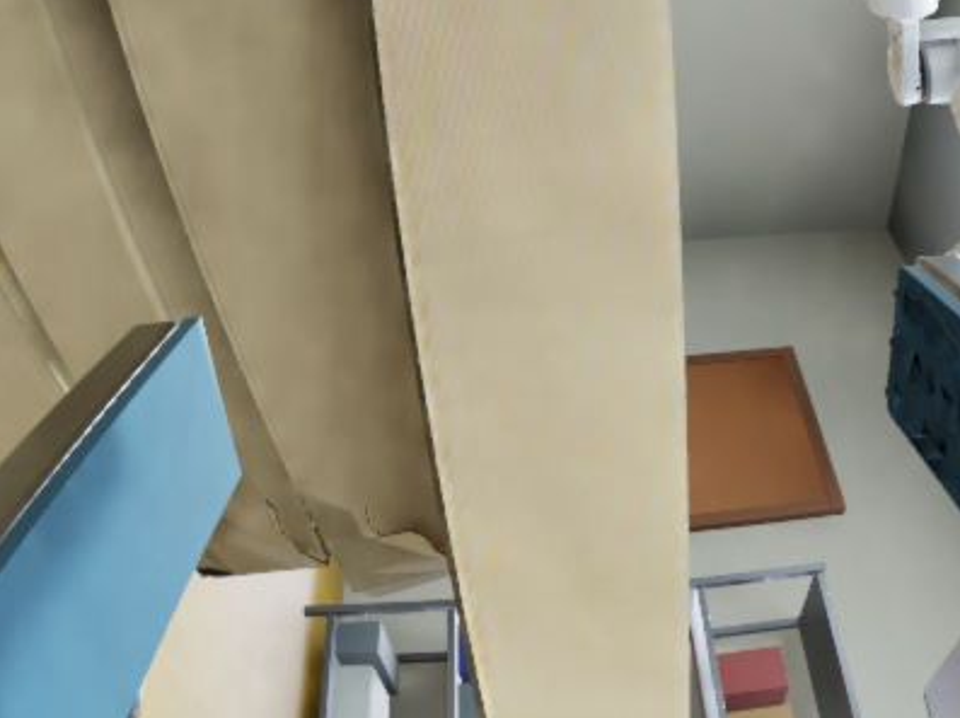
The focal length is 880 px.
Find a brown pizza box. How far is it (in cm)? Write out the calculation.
Pixel: (569, 76)
Opposite edges: (392, 159), (676, 139)
Apparent size = √((676 − 392)² + (159 − 139)²) = 285 px
Actual size ≈ 4.1 cm
Depth = focal length × actual size / apparent size = 880 × 4.1 / 285 = 12.7 cm
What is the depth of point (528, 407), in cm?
13.3
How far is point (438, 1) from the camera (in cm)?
10.7
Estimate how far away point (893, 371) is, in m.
0.097
